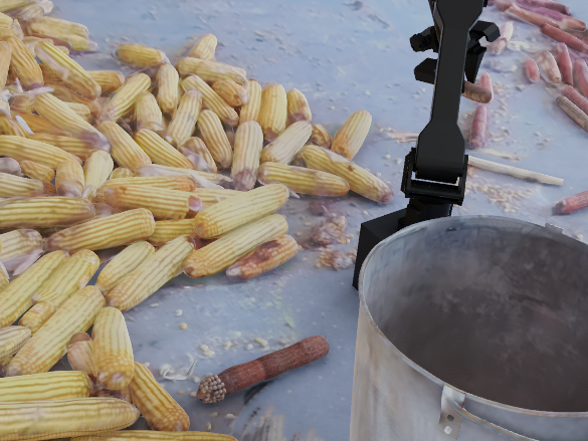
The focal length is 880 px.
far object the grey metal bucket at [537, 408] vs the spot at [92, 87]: The spot at [92, 87]
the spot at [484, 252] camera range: 1029 mm
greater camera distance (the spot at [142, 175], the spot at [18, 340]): The spot at [142, 175]
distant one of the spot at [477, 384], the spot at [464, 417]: The spot at [477, 384]
